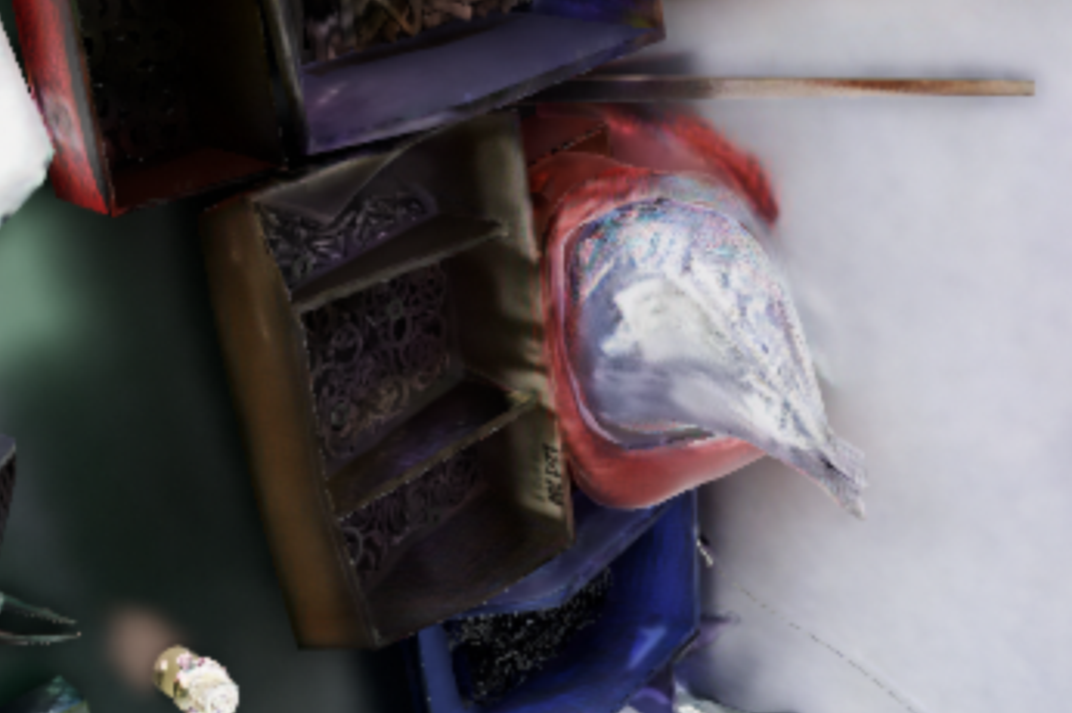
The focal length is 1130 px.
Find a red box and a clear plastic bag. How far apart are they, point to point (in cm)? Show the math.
Red box: pixel (218, 54), depth ≈ 43.0 cm
Clear plastic bag: pixel (707, 327), depth ≈ 50.1 cm
Gap across the image ≈ 23.5 cm
Depth gap = 50.1 - 43.0 = 7.1 cm
Straight-line distance = sqrt(gap across the image^2 + depth gap^2) = sqrt(23.5^2 + 7.1^2) = 24.5 cm
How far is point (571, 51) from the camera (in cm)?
49.6
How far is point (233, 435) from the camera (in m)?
0.486
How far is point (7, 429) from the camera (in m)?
0.400
